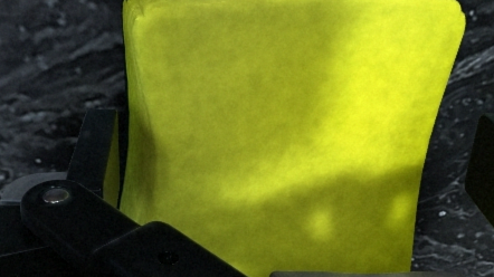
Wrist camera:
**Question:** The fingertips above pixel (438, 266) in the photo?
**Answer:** Yes.

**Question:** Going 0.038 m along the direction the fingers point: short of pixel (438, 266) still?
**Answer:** No

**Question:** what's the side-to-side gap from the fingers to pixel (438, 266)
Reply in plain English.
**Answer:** In the left-right direction, pixel (438, 266) is displaced from the claw by 0.056 m right.

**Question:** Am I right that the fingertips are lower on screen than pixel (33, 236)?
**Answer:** No.

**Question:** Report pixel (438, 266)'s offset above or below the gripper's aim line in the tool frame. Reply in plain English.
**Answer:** Measured in the wrist cam image, pixel (438, 266)'s vertical distance from the end effector's aim line is 0.060 m down.

